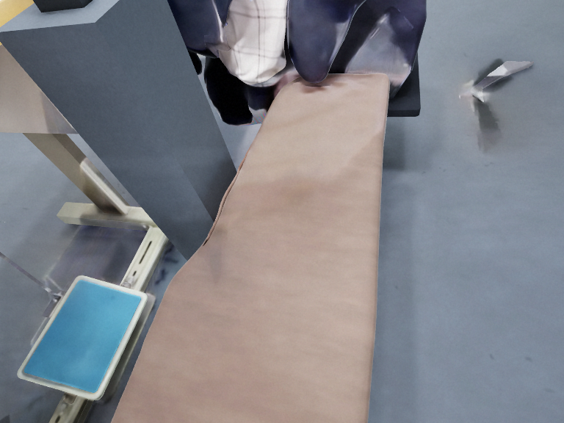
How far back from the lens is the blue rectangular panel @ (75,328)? 83.8 centimetres
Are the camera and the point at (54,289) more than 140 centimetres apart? No
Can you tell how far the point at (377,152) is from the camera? 53.7 centimetres
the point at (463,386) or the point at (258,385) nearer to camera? The point at (258,385)
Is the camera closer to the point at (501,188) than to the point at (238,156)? Yes
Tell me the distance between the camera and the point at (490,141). 110.3 centimetres
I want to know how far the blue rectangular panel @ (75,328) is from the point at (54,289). 30.3 centimetres
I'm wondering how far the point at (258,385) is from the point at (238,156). 102.5 centimetres
